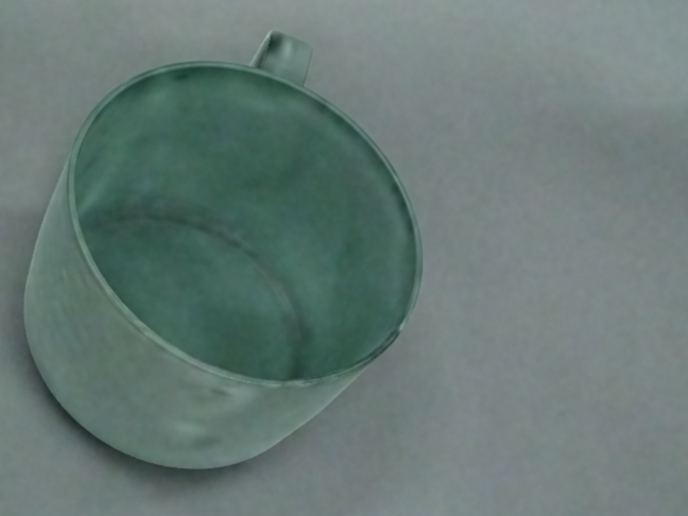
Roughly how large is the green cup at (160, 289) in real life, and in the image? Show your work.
Real size ≈ 14.1 cm
Opposite edges: (39, 372), (375, 143)
Size in the image = √((375 − 39)² + (372 − 143)²) = 407 px
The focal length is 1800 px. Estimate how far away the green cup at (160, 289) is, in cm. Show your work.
Depth = focal length × real size / size in the image = 1800 × 14.1 / 407 = 62.4 cm
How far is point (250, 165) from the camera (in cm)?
65.9
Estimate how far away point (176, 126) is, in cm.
64.0
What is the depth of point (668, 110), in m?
0.817
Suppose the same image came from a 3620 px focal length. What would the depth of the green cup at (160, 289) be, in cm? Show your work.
Depth = focal length × real size / size in the image = 3620 × 14.1 / 407 = 125.4 cm
